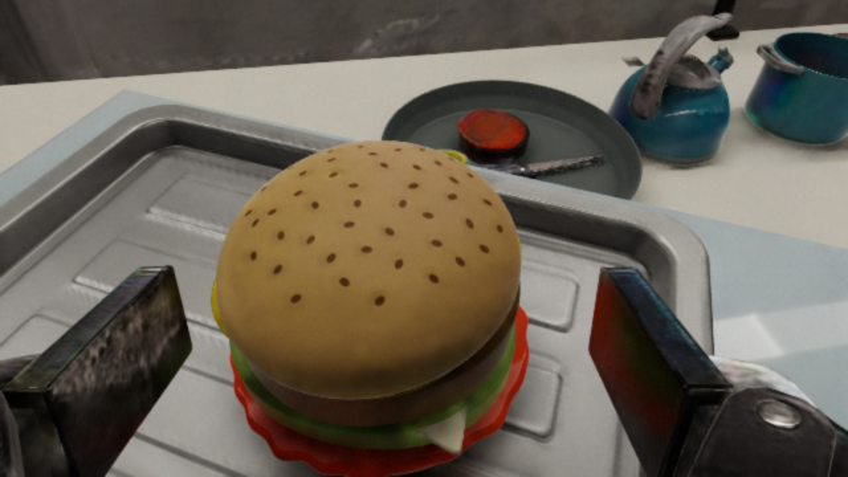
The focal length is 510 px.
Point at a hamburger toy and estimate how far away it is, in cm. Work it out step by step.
Position in the image: (423, 255)
Edges: (217, 323), (520, 295)
Size in the image = √((520 − 217)² + (323 − 295)²) = 304 px
Real size ≈ 6.0 cm
Distance from the camera = focal length × real size / size in the image = 510 × 6.0 / 304 = 10.1 cm
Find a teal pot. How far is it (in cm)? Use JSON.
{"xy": [806, 81], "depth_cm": 51.6}
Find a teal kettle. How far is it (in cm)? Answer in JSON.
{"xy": [685, 135], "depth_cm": 50.5}
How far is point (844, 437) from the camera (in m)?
0.064
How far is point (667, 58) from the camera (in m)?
0.477
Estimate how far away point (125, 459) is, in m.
0.126
